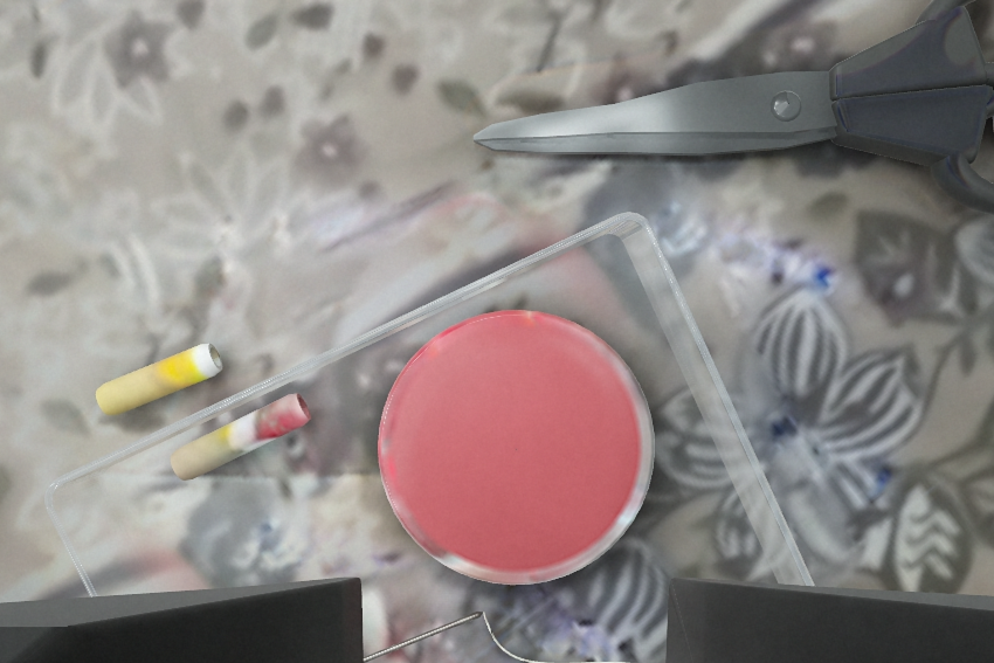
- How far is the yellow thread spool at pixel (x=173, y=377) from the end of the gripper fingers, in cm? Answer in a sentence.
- Measured from the fingertips, the yellow thread spool at pixel (x=173, y=377) is 7.4 cm away.
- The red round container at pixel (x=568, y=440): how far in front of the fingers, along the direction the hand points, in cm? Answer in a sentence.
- The remaining forward travel before the fingers are even with the red round container at pixel (x=568, y=440) is 3.5 cm.
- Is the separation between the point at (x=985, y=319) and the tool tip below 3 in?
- no
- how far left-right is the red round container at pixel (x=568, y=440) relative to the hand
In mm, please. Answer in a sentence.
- With respect to the gripper tips, the lateral displacement of the red round container at pixel (x=568, y=440) is 11 mm right.
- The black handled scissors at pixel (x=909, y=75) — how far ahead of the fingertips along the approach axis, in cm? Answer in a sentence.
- Looking down the gripper's axis, the fingertips are behind the black handled scissors at pixel (x=909, y=75) by 4.1 cm.
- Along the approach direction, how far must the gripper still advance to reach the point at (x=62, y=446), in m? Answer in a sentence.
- The forward offset of the point at (x=62, y=446) from the gripper's fingertips along the tool axis is 0.043 m.
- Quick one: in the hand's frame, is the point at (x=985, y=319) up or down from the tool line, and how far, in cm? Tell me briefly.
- Move 3.7 cm up.
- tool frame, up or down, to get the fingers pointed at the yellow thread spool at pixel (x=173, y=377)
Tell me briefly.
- Shift up.
